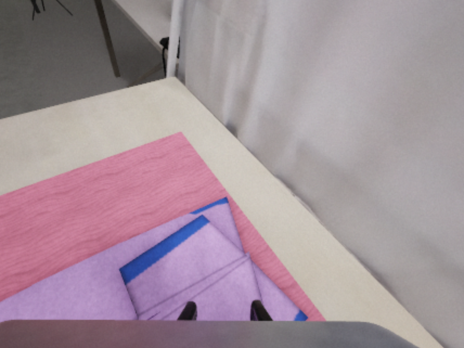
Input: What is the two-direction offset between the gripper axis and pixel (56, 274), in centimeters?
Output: 16.6 centimeters left / 1.6 centimeters down.
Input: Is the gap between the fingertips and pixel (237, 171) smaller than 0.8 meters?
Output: Yep.
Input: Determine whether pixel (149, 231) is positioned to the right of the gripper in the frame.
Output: Nope.
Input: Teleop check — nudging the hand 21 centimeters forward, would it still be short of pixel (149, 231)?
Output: Nope.
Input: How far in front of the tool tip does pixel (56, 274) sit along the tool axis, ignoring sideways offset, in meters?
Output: Roughly 0.071 meters.
